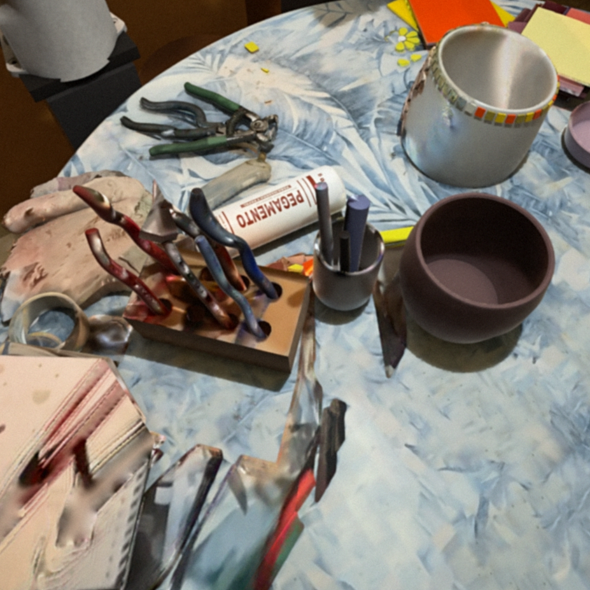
how about the tape roll at <19, 335>, is it farther than 1.1 m from the camera
True or false? false
Who's closer to the camera, the spot at <278, 498> or the blue handled pliers at <222, 238>? the blue handled pliers at <222, 238>
In this picture, how far from the camera is the red handled pliers at <104, 207>? No need to be exact. 0.40 m
